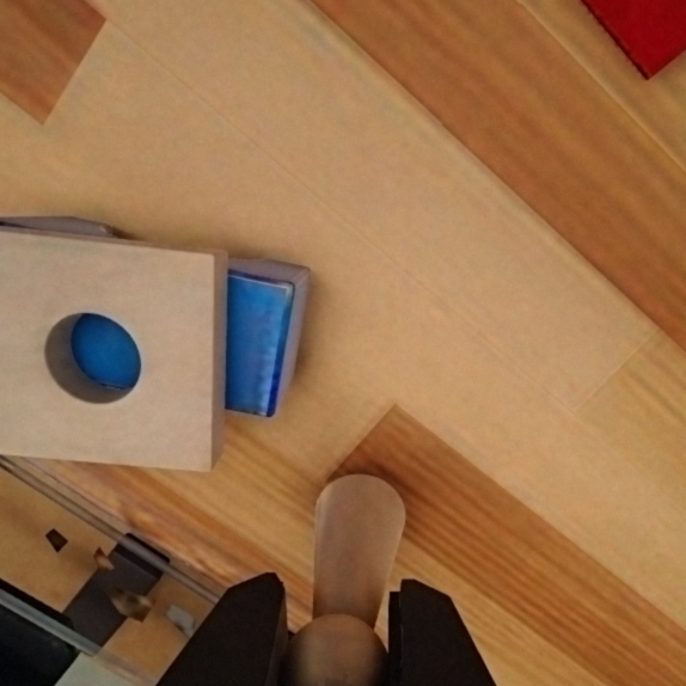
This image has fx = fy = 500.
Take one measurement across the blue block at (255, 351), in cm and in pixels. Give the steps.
Physical span ≈ 3.6 cm
Edges: (245, 413), (271, 259)
Span in the image = √((271 − 245)² + (413 − 259)²) = 156 px
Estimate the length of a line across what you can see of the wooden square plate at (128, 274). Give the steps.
Physical span ≈ 4.4 cm
Edges: (100, 462), (119, 239)
Span in the image = √((119 − 100)² + (462 − 239)²) = 224 px
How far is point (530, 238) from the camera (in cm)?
12.5
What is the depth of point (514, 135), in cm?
11.9
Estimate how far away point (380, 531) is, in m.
0.115
